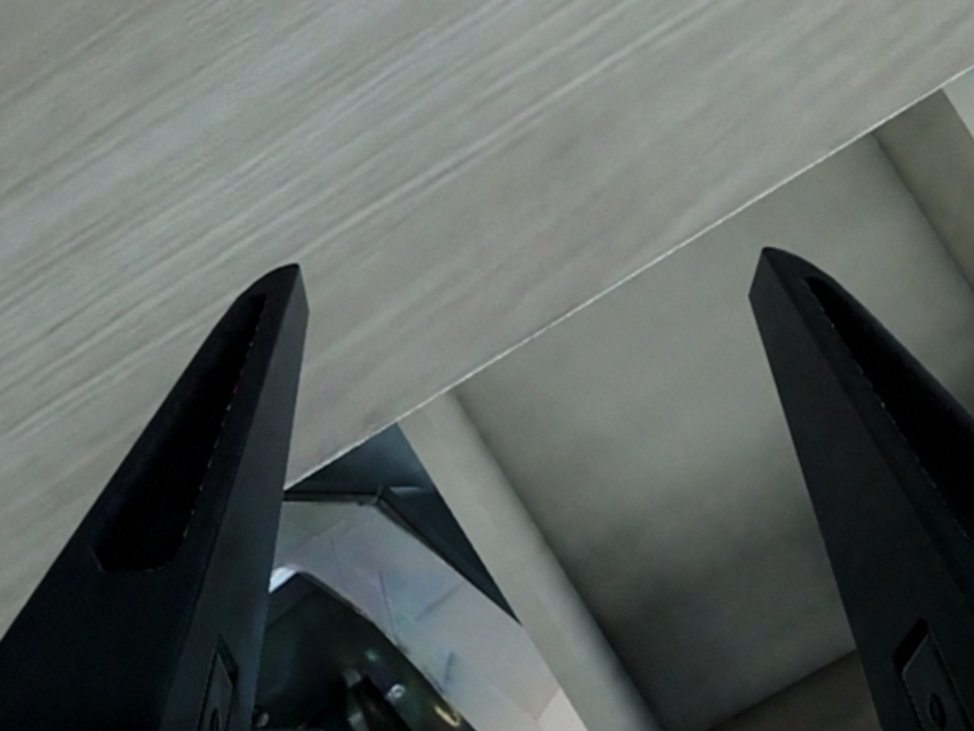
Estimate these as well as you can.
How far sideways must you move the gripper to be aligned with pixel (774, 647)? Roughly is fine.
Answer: Maybe 14 cm right.
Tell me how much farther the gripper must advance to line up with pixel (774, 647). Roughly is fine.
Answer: Looks like 10 cm.
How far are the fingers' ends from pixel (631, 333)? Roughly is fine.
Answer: 30 cm in a straight line.
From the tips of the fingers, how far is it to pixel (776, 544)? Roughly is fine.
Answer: Around 34 cm, I'd say.
